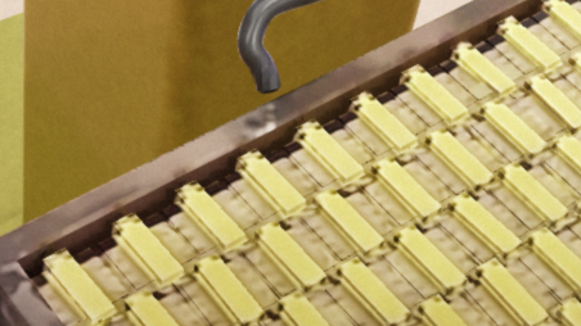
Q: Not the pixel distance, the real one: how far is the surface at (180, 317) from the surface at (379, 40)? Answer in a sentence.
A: Taking depth into account, the surface at (180, 317) and the surface at (379, 40) are 400 millimetres apart.
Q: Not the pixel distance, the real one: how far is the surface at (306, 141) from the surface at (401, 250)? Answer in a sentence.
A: Taking depth into account, the surface at (306, 141) and the surface at (401, 250) are 35 millimetres apart.
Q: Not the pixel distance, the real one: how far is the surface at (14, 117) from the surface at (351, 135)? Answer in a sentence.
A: Taking depth into account, the surface at (14, 117) and the surface at (351, 135) are 654 millimetres apart.
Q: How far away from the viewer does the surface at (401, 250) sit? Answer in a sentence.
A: The estimated depth of the surface at (401, 250) from the camera is 318 millimetres.
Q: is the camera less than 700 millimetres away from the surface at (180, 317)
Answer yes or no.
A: Yes.
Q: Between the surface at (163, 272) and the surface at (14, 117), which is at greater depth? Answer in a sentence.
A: For the surface at (163, 272) versus the surface at (14, 117), the deeper object is the surface at (14, 117).
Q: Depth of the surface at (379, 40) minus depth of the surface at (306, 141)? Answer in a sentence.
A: In this image, the surface at (379, 40) is behind the surface at (306, 141) by roughly 350 millimetres.
